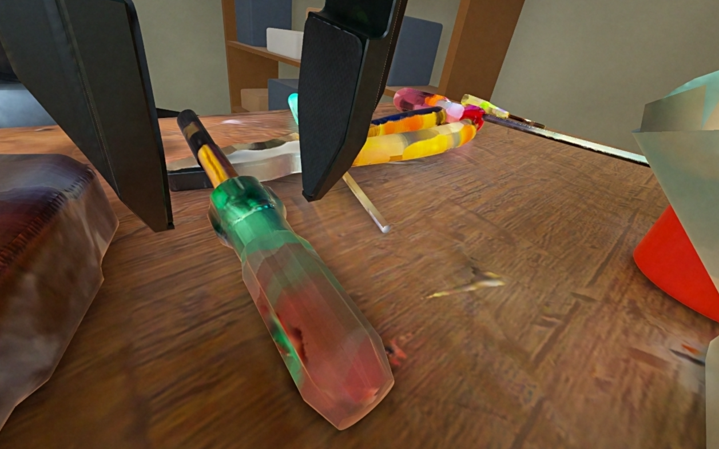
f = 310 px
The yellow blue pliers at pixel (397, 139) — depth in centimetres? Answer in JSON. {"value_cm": 18.4}
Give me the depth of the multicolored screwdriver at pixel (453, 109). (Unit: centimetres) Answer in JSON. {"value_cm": 30.4}
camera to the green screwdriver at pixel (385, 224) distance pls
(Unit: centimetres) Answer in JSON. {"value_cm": 13.9}
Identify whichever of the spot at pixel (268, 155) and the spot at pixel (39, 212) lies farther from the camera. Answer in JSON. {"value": "spot at pixel (268, 155)"}
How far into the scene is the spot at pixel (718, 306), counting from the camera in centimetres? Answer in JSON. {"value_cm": 11.8}
